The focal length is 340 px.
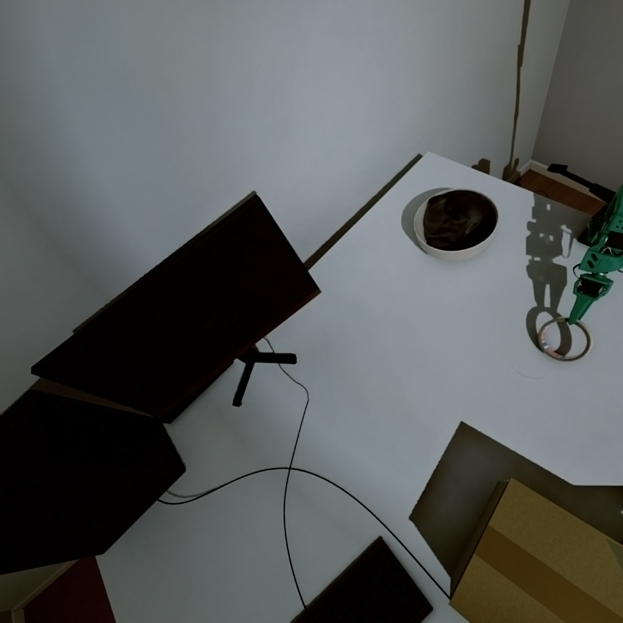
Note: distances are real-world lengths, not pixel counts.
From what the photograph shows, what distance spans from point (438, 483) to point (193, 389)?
24.44 inches

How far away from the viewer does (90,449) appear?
69.8 centimetres

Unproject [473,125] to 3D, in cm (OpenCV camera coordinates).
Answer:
(61.1, -70.5, 130.4)

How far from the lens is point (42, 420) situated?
65.9cm

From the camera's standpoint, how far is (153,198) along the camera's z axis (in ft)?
2.63

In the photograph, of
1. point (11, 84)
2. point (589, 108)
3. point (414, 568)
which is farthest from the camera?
point (589, 108)

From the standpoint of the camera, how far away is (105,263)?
0.84m

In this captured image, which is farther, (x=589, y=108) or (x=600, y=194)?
(x=589, y=108)

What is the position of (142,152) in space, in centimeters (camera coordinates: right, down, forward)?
(-35.7, -33.7, 73.0)

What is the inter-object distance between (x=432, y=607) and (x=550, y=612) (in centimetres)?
23.2

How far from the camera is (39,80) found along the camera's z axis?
0.57 meters

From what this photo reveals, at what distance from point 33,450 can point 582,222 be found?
1284 millimetres

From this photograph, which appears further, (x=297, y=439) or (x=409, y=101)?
(x=409, y=101)

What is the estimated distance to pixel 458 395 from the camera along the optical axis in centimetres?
77.8

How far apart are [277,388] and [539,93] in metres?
1.59

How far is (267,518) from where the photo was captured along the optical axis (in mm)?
801

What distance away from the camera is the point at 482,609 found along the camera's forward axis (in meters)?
0.50
